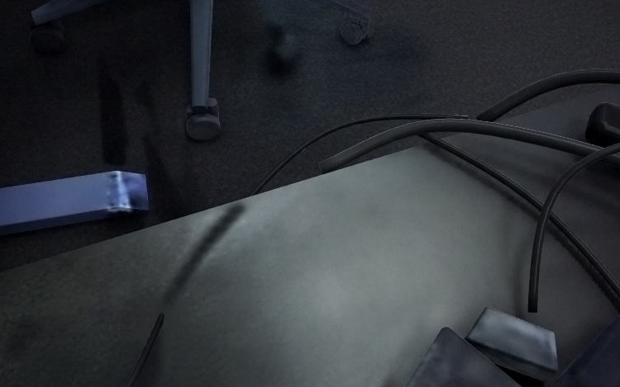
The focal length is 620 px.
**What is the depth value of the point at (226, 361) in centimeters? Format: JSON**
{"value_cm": 19.5}

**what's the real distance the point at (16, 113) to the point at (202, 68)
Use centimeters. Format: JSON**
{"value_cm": 37.7}

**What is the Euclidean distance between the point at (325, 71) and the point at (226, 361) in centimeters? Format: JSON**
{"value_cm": 111.3}

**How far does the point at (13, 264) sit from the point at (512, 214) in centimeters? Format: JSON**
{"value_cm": 95.7}

